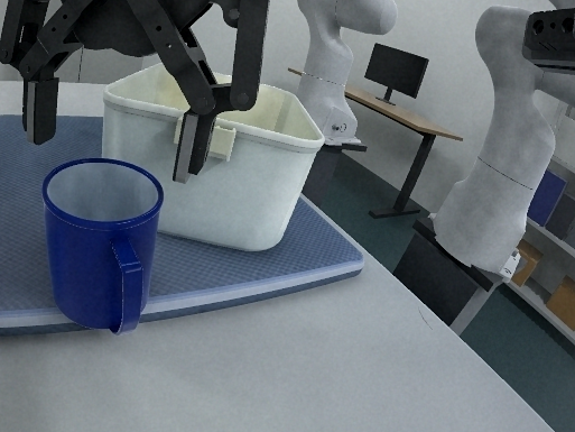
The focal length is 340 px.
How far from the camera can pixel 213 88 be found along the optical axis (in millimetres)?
147

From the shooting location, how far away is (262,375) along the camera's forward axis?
0.23 m

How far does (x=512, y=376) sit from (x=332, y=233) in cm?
166.4

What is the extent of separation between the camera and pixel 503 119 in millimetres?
409

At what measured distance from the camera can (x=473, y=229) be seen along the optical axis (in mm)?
456

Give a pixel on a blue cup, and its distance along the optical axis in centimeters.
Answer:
(112, 259), 16.4 centimeters

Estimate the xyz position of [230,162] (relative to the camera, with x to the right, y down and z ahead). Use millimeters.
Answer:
(-45, -42, 265)

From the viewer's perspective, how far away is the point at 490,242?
1.465 ft

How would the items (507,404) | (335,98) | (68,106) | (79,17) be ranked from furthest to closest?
(335,98)
(68,106)
(507,404)
(79,17)

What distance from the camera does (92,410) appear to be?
0.524 feet

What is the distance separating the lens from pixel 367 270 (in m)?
0.39

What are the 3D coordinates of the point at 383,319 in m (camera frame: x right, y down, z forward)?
(0.098, 0.103, 0.325)

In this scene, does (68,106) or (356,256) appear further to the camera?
(68,106)

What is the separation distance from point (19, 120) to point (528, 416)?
0.75 metres

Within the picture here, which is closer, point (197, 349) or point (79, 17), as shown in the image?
point (79, 17)

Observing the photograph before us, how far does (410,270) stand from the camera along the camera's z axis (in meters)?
0.54

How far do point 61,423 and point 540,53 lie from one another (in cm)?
29.9

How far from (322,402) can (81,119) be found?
52.0cm
